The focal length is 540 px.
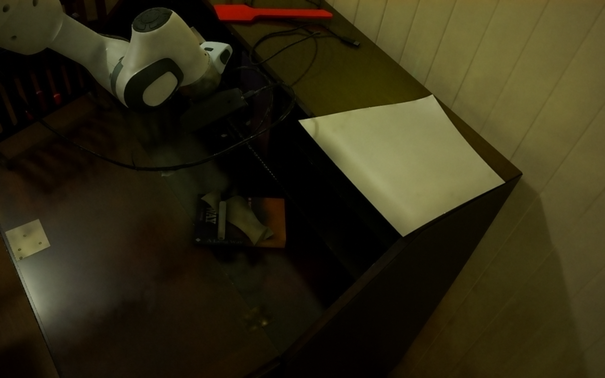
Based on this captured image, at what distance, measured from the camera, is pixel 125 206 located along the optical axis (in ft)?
3.75

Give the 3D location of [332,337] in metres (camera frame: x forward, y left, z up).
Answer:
(1.008, -0.055, -0.278)

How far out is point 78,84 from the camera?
1.25m

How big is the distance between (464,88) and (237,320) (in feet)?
2.09

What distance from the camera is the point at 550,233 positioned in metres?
1.04

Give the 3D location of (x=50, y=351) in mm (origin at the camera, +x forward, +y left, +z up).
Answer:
(945, 442, -286)

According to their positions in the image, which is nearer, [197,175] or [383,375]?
[197,175]

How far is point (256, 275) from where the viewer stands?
1.07m

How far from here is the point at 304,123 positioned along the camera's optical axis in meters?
1.01

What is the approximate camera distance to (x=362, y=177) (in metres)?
0.94

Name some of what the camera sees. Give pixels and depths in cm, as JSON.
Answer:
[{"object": "off-white curved sheet", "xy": [246, 221], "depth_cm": 109.5}, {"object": "black cable", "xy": [344, 38], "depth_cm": 119.9}, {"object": "white paper sheet", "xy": [399, 142], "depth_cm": 100.8}]

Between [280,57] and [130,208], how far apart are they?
17.75 inches

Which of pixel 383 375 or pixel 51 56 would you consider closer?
pixel 51 56

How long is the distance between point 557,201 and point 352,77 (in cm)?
46.6

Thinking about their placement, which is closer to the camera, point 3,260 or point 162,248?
point 162,248

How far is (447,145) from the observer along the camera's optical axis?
3.348 ft

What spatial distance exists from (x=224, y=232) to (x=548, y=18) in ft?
2.30

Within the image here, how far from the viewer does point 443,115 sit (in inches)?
42.17
